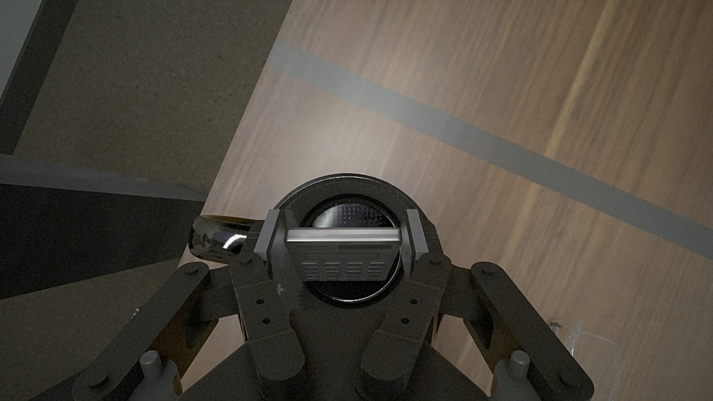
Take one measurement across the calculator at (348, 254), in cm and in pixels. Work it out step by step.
Actual size ≈ 5.4 cm
Edge pixels: (289, 254), (397, 254)
Size in the image = 397 - 289 = 108 px
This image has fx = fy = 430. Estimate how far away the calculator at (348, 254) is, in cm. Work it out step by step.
Distance from the camera = focal length · actual size / size in the image = 430 · 5.4 / 108 = 21.5 cm
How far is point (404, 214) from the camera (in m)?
0.193
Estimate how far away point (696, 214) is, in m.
0.315
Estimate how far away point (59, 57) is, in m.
1.202
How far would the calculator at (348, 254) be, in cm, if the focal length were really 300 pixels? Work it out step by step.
Distance from the camera = focal length · actual size / size in the image = 300 · 5.4 / 108 = 15.0 cm
